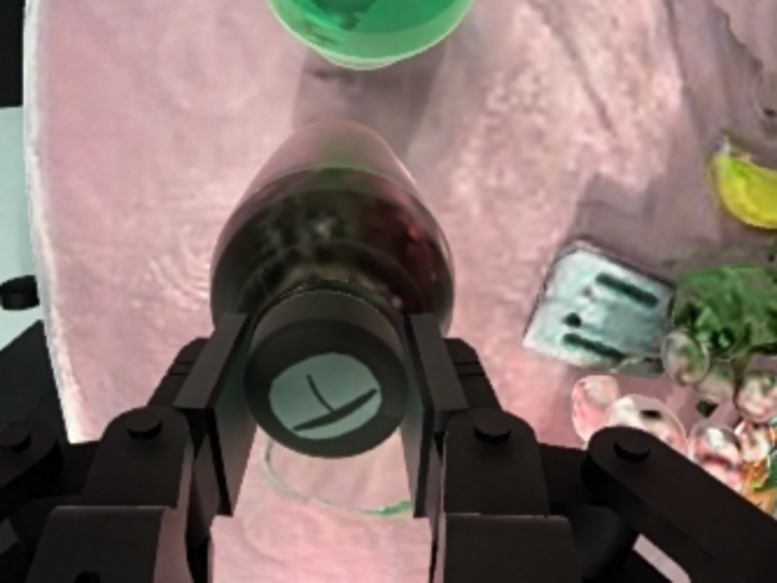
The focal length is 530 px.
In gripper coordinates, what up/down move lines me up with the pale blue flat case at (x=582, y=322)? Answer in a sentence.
For the arm to point straight at the pale blue flat case at (x=582, y=322), its up/down shift in gripper coordinates is 6.7 cm down.
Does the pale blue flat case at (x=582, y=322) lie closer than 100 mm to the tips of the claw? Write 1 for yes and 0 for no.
0
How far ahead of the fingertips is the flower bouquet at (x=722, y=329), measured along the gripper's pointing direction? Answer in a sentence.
Measured along the approach axis, the fingertips are short of the flower bouquet at (x=722, y=329) by 13.3 cm.
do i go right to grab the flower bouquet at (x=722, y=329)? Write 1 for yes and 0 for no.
1
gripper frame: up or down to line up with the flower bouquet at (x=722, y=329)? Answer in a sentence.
In the end effector's frame, the vertical direction toward the flower bouquet at (x=722, y=329) is down.
